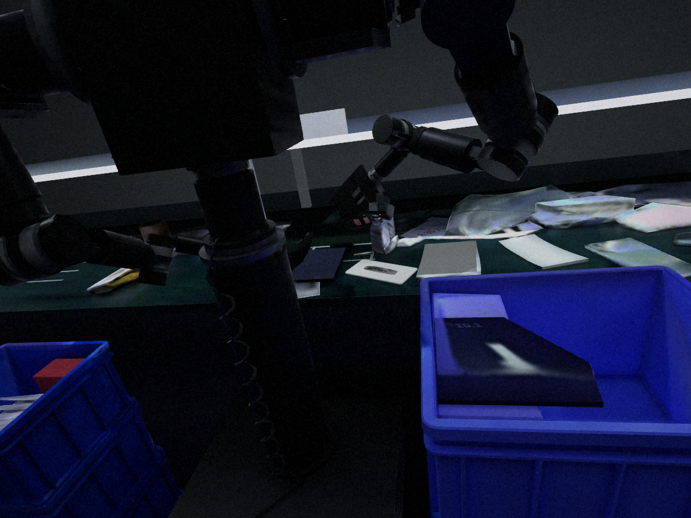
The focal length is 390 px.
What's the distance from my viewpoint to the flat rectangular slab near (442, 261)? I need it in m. roughly 1.12m
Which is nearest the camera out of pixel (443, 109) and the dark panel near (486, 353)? the dark panel near (486, 353)
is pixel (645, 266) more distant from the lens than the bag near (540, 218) no
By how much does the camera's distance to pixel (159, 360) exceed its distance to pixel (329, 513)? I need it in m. roughly 1.37m
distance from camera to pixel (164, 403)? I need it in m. roughly 1.89m
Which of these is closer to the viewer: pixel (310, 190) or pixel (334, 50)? pixel (334, 50)
